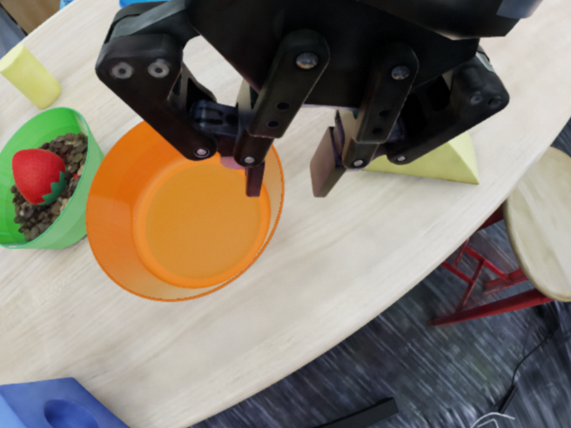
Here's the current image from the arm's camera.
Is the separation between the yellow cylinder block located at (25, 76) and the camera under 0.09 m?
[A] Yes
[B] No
B
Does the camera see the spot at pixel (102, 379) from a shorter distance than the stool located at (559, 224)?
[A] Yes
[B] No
A
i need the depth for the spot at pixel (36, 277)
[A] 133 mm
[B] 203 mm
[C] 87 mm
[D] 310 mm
B
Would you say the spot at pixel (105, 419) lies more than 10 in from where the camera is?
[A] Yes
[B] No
B
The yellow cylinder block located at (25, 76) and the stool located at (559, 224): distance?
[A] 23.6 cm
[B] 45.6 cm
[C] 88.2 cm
C
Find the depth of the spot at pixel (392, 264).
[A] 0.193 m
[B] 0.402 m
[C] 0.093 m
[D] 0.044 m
A
